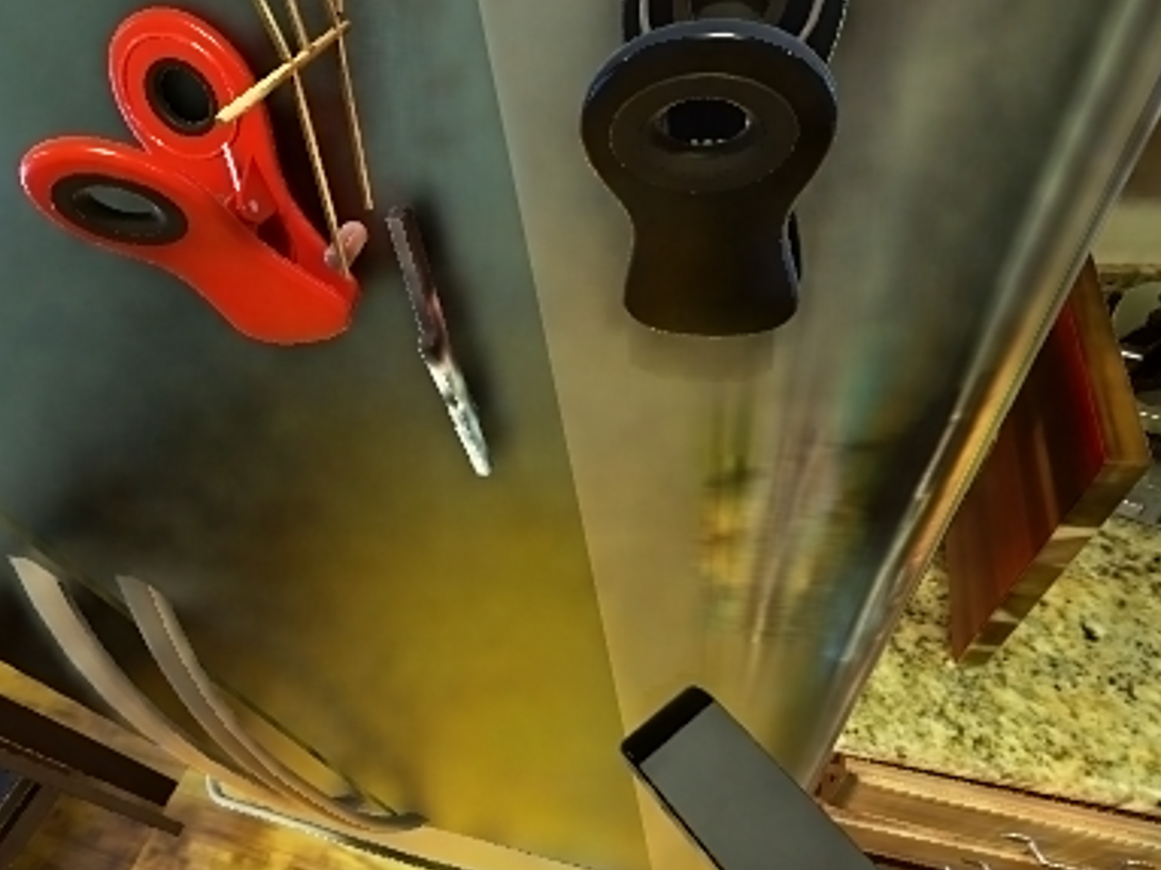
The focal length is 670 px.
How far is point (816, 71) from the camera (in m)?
0.078
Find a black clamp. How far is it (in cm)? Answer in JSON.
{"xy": [768, 98], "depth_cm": 8.1}
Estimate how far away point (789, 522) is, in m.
0.208
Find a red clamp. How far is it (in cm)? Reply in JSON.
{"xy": [216, 210], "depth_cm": 12.5}
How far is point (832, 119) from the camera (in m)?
0.084
